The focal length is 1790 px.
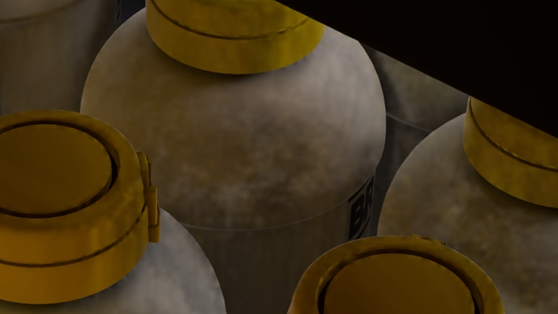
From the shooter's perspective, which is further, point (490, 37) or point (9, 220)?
point (9, 220)

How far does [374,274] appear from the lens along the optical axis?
13.58 inches

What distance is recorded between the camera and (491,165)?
15.45 inches

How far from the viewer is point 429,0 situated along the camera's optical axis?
0.18 m

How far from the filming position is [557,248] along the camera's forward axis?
0.39 metres

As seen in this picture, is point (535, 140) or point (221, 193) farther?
point (221, 193)

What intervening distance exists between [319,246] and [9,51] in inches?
4.51

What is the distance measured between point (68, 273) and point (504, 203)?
101mm

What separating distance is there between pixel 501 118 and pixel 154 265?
0.265 ft

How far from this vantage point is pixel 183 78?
42.8 cm

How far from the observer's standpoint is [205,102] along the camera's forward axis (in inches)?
16.70

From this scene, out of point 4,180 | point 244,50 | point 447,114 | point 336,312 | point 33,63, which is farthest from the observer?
point 33,63

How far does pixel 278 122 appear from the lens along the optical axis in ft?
1.39

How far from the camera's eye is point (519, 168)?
1.269 feet

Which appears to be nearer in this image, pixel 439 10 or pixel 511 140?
pixel 439 10

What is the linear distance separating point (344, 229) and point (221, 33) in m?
0.07

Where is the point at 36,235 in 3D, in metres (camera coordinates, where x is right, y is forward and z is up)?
(-0.048, 0.352, -0.015)

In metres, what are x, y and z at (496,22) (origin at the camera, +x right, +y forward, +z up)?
(0.021, 0.177, 0.013)

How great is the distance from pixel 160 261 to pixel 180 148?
50 millimetres

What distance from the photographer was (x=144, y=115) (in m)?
0.43

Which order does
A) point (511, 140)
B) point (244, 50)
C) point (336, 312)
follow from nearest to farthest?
point (336, 312)
point (511, 140)
point (244, 50)

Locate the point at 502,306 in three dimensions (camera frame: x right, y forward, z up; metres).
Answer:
(0.042, 0.340, -0.028)

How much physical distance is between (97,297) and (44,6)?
148mm
